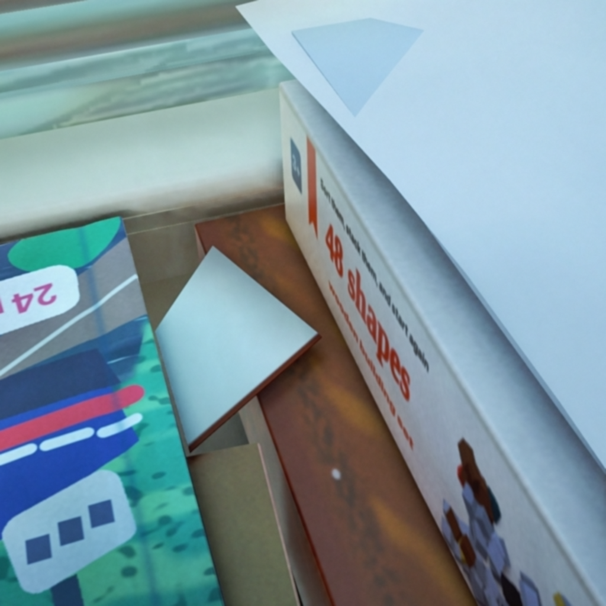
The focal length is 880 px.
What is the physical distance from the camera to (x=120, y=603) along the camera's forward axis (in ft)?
0.590

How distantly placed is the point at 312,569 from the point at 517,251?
0.303 feet

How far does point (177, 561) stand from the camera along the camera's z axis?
0.610 feet

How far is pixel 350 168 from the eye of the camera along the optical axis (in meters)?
0.222

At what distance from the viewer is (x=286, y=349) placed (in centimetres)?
23.9

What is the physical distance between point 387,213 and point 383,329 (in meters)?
0.027

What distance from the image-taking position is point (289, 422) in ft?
0.757

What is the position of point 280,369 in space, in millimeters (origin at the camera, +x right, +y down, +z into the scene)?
(-6, 18, 234)

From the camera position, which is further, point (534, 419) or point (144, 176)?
point (144, 176)

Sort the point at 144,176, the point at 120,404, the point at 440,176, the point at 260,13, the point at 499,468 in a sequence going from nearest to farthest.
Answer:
the point at 499,468 < the point at 440,176 < the point at 120,404 < the point at 260,13 < the point at 144,176

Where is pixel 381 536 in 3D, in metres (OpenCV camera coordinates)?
(0.018, 0.054, 0.205)

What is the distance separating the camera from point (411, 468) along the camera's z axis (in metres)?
0.210

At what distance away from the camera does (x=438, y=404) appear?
0.595ft

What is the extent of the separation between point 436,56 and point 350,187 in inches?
1.84

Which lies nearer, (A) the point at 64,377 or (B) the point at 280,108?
(A) the point at 64,377

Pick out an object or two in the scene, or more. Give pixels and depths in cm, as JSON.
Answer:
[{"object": "white card", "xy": [215, 333], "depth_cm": 24.2}]

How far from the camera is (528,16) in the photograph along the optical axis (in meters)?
0.242

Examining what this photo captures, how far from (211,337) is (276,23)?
3.62 inches
